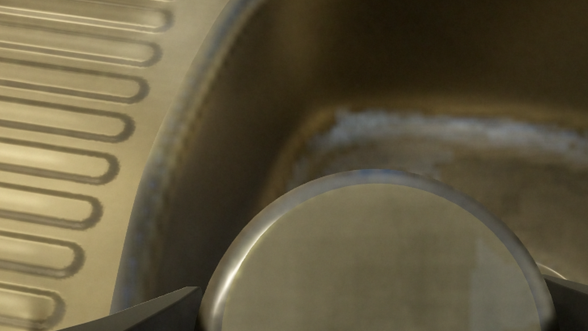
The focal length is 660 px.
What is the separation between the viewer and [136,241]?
299mm

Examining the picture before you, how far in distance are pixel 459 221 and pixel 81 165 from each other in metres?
0.258

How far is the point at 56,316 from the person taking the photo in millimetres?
282

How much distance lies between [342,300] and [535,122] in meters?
0.446

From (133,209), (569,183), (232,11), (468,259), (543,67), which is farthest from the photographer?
(569,183)

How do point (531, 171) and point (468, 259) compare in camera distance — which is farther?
point (531, 171)

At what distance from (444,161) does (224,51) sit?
21.7 centimetres

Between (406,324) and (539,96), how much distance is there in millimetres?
430

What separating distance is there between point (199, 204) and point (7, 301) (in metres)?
0.109

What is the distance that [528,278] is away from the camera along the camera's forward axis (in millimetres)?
87

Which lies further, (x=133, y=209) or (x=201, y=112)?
(x=201, y=112)

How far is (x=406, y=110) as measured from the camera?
50.4 cm

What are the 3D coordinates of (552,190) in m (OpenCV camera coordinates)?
(0.193, 0.019, 0.485)

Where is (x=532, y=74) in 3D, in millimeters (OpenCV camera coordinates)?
(168, -64, 459)

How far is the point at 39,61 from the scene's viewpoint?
352 mm

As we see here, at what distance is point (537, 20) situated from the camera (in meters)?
0.418

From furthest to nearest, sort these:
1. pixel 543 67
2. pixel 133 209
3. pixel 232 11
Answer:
1. pixel 543 67
2. pixel 232 11
3. pixel 133 209

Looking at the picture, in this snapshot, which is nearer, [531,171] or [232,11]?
[232,11]

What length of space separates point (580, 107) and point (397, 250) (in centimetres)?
43.6

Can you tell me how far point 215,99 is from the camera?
1.165ft

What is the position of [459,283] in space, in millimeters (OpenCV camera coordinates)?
(22, 16, 88)

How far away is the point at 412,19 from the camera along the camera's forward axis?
0.431 meters

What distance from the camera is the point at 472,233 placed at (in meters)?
0.090
